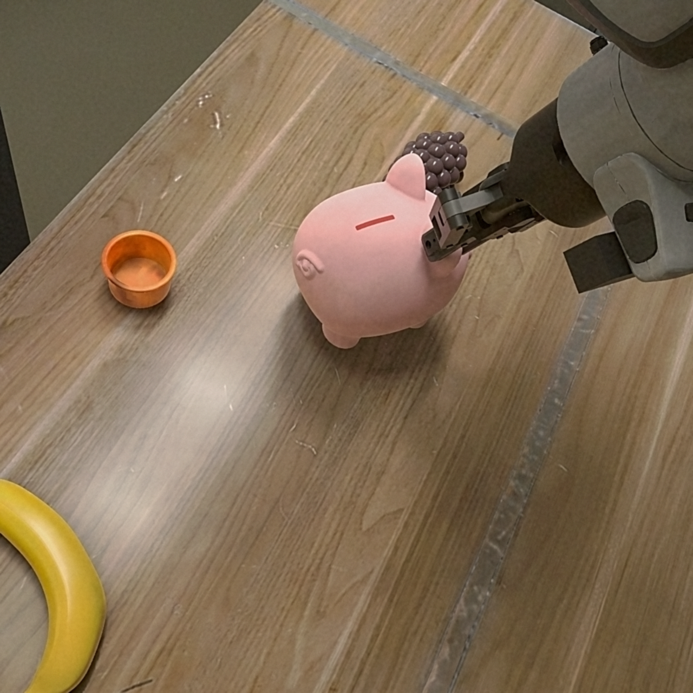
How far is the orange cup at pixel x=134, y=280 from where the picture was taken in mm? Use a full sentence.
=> The camera is separated from the orange cup at pixel x=134, y=280 by 698 millimetres.
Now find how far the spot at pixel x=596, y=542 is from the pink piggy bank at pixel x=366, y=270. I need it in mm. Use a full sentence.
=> A string stretched from the pink piggy bank at pixel x=366, y=270 to the spot at pixel x=596, y=542 would measure 305 millimetres.
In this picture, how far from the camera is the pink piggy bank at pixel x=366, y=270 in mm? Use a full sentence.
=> From where the picture was taken, the pink piggy bank at pixel x=366, y=270 is about 606 millimetres away.
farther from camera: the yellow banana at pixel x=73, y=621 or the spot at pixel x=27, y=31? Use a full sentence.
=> Between the spot at pixel x=27, y=31 and the yellow banana at pixel x=73, y=621, the one that lies farther from the camera is the spot at pixel x=27, y=31.
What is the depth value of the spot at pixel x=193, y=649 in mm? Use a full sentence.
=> From where the picture was taken, the spot at pixel x=193, y=649 is about 578 millimetres away.
